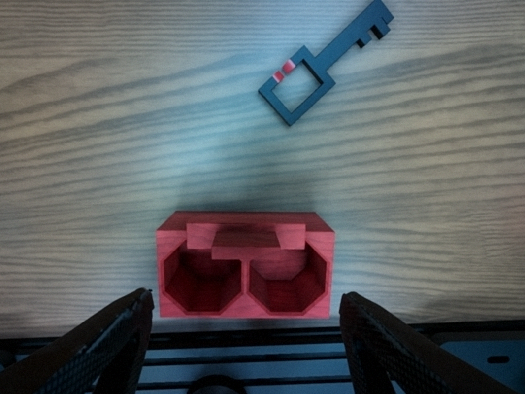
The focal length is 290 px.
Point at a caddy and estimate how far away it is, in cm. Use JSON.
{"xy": [245, 244], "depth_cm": 12.9}
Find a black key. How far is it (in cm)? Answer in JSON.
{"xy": [377, 18], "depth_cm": 18.5}
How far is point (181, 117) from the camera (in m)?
0.20
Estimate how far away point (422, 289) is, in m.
0.23
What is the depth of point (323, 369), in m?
0.22
